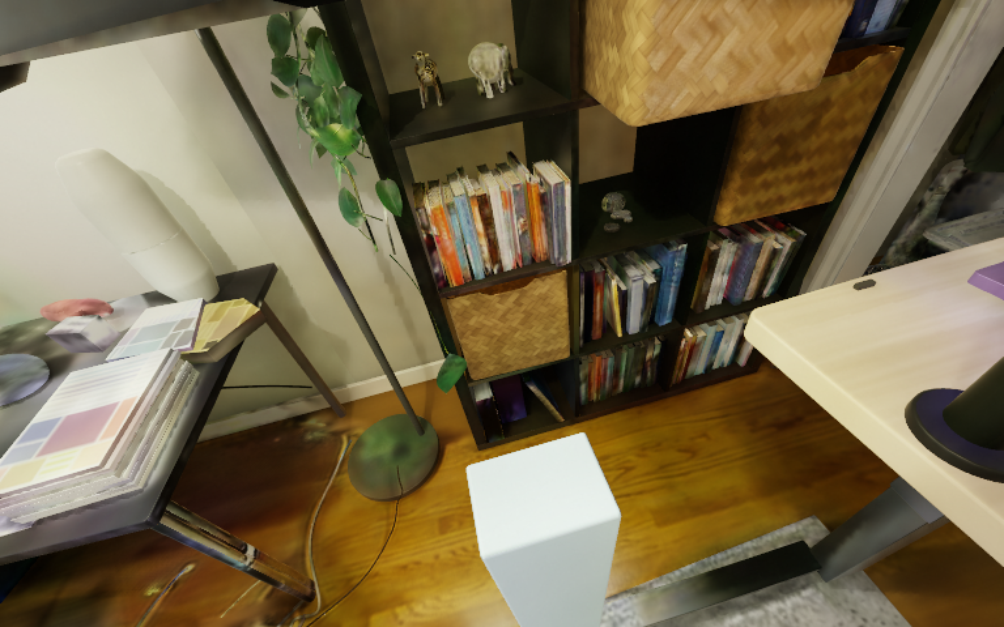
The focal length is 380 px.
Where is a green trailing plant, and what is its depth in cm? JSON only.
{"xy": [324, 120], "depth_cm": 70.7}
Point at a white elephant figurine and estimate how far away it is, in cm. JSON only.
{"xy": [486, 54], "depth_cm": 74.4}
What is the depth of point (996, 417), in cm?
23.3
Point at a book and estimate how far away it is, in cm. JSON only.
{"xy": [510, 178], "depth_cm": 82.6}
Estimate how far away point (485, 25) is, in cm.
92.1
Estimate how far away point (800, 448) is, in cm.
124.5
